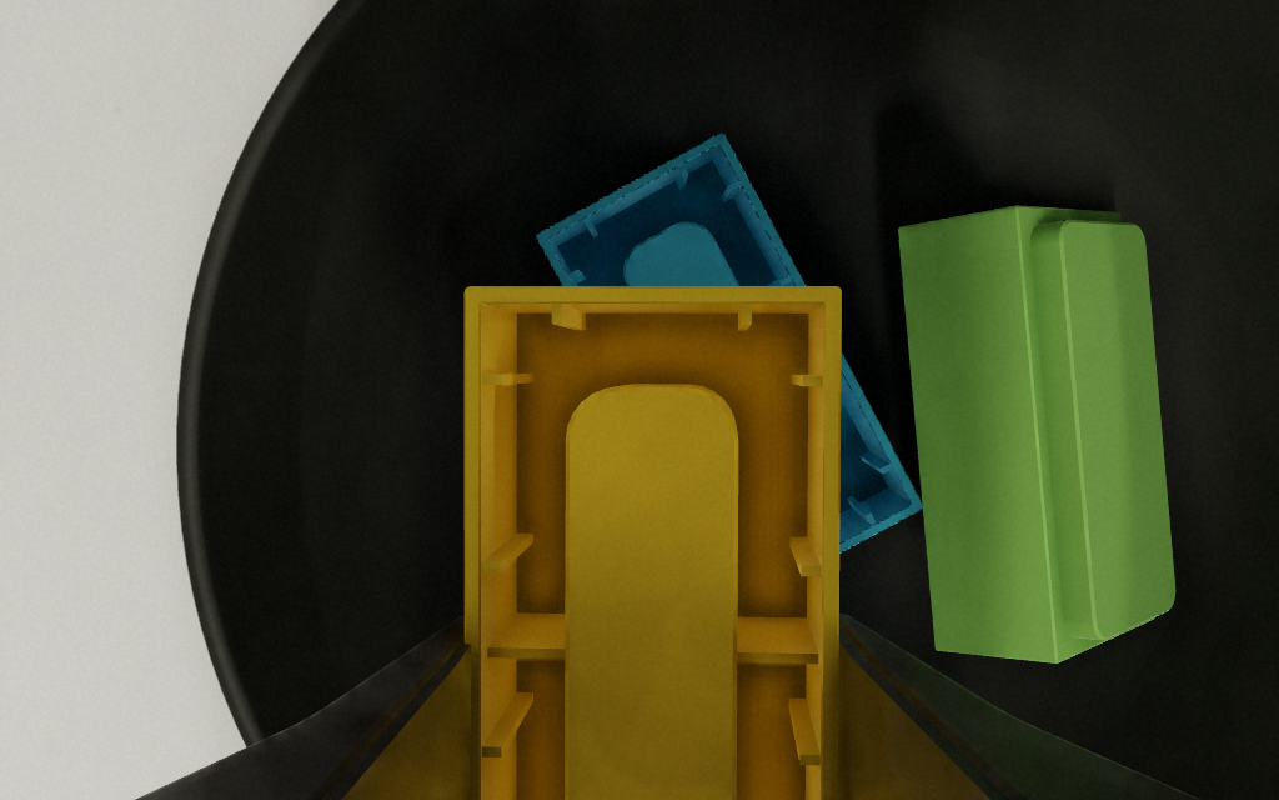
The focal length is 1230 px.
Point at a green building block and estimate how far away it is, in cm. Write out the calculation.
Pixel: (1001, 368)
Edges: (1019, 205), (1059, 662)
Size in the image = √((1059 - 1019)² + (662 - 205)²) = 459 px
Physical size ≈ 6.3 cm
Depth = focal length × physical size / size in the image = 1230 × 6.3 / 459 = 16.9 cm
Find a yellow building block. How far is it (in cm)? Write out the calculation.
Pixel: (666, 650)
Edges: (464, 543), (839, 543)
Size in the image = 839 - 464 = 375 px
Physical size ≈ 3.1 cm
Depth = focal length × physical size / size in the image = 1230 × 3.1 / 375 = 10.2 cm
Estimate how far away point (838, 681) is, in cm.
10.5
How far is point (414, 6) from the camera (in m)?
0.155
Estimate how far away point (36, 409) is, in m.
0.215
